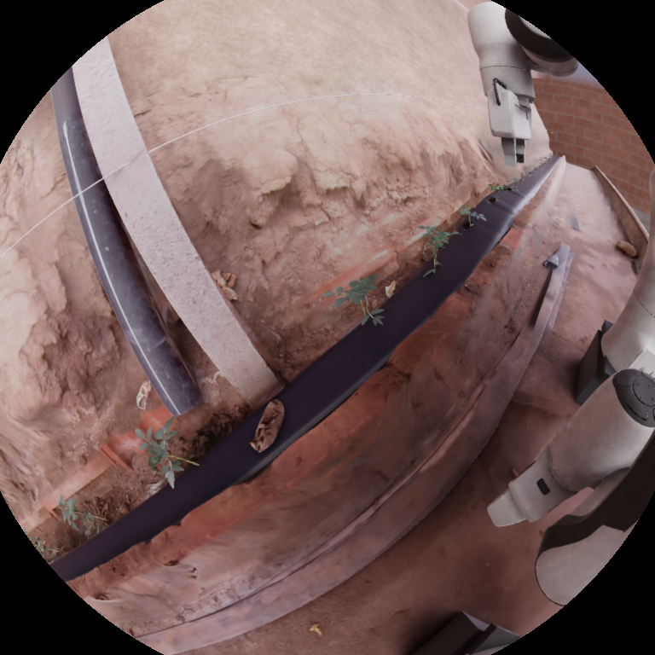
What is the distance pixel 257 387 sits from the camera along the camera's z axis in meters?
0.42

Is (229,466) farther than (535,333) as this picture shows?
No

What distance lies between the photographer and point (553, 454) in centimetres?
17.5

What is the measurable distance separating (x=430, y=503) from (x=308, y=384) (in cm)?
30.1

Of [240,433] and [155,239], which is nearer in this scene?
[155,239]

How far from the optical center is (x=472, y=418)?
16.09 inches

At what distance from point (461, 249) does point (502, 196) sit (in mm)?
613

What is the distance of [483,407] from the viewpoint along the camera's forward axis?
41.5cm

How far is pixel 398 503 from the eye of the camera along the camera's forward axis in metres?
0.34

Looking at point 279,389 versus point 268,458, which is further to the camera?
point 279,389

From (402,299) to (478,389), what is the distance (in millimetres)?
260

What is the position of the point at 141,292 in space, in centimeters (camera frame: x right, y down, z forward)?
(-31.4, -6.0, 34.1)

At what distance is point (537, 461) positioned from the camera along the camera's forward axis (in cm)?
19.1

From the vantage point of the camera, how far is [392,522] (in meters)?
0.31

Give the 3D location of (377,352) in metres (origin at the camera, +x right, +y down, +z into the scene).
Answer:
(0.092, 0.046, 0.457)

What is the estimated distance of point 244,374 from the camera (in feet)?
1.33

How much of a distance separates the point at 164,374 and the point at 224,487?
21.4cm
